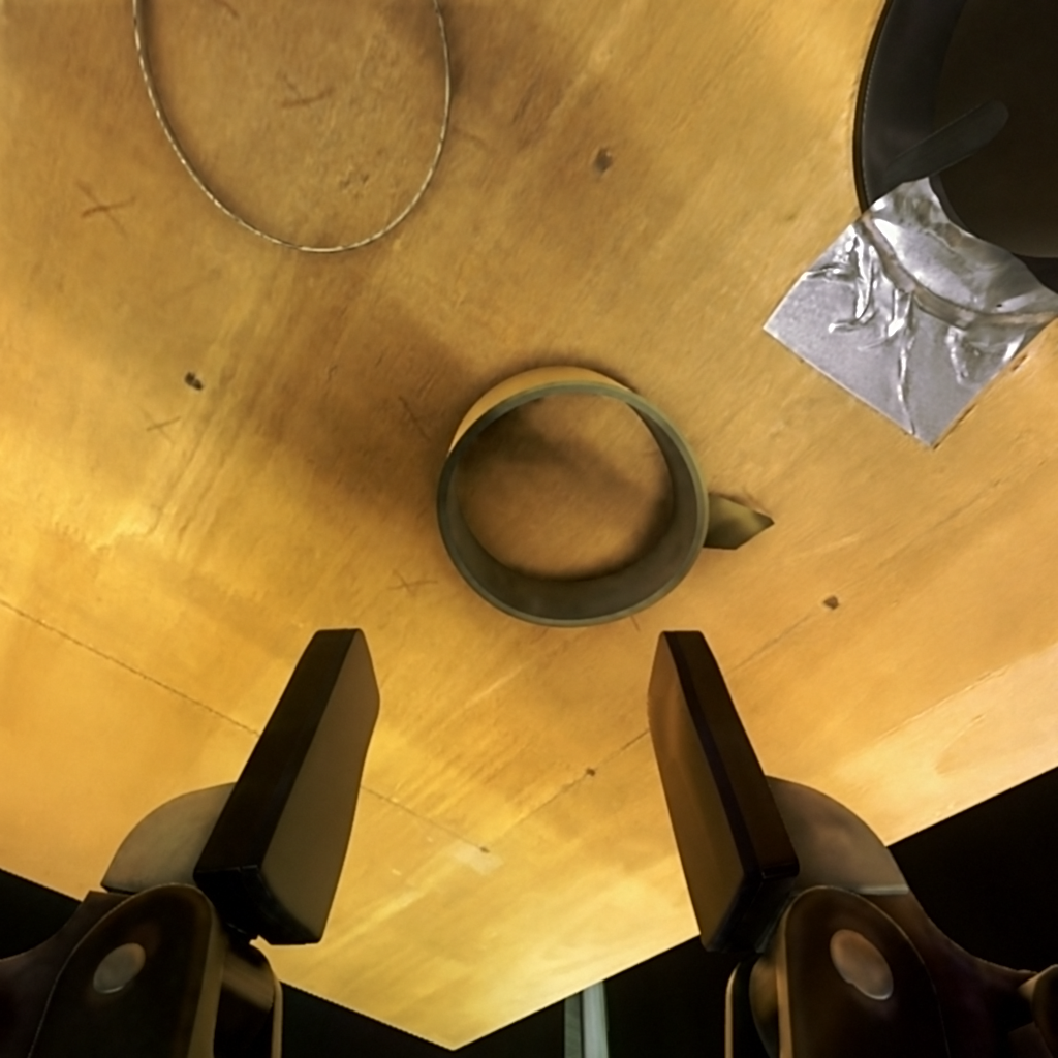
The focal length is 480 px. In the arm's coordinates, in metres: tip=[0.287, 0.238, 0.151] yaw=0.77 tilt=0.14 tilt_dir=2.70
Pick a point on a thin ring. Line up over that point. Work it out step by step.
Thin ring: at (150, 82)
Spot straight below the gripper: (530, 481)
Offset right in the image ≈ -0.099 m
Offset up in the image ≈ 0.108 m
Image right, in the arm's axes = (cos(yaw), sin(yaw)) = (cos(0.77), sin(0.77)) = (0.718, 0.696)
Image up, in the arm's axes = (-sin(yaw), cos(yaw)) = (-0.696, 0.718)
Move = offset right × image right + offset up × image up = -0.099 × (0.718, 0.696) + 0.108 × (-0.696, 0.718) = (-0.146, 0.009) m
New position = tip + move = (0.287, 0.238) + (-0.146, 0.009) = (0.141, 0.247) m
Length of the move = √((-0.146)² + 0.009²) = 0.146 m
Lined up to begin with (within 0.02 m)? 0.146 ≥ 0.02, so no
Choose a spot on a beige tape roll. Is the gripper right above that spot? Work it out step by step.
Beige tape roll: at (597, 608)
Spot straight below the gripper: (530, 481)
Offset right in the image ≈ 0.024 m
Offset up in the image ≈ -0.039 m
Image right, in the arm's axes = (cos(yaw), sin(yaw)) = (cos(0.77), sin(0.77)) = (0.718, 0.696)
Image up, in the arm's axes = (-sin(yaw), cos(yaw)) = (-0.696, 0.718)
Move = offset right × image right + offset up × image up = 0.024 × (0.718, 0.696) + (-0.039) × (-0.696, 0.718) = (0.044, -0.011) m
New position = tip + move = (0.287, 0.238) + (0.044, -0.011) = (0.331, 0.227) m
Length of the move = √(0.044² + (-0.011)²) = 0.045 m
Lined up (within 0.02 m)? 0.045 ≥ 0.02, so no
